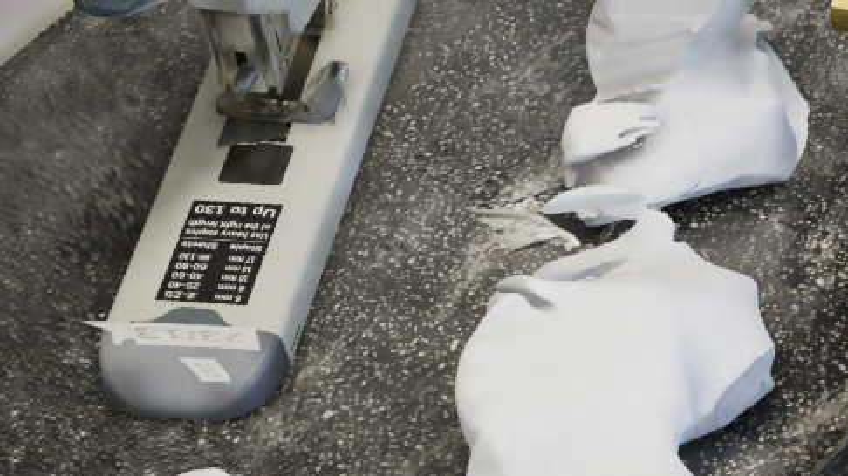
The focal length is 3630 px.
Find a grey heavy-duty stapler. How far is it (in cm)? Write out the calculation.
Location: (215, 297)
Opposite edges: (165, 171), (336, 228)
Size in the image = √((336 - 165)² + (228 - 171)²) = 180 px
True size ≈ 8.4 cm
Depth = focal length × true size / size in the image = 3630 × 8.4 / 180 = 169.4 cm
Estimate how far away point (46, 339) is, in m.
1.589
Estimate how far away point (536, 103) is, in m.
1.664
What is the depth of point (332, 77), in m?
1.635
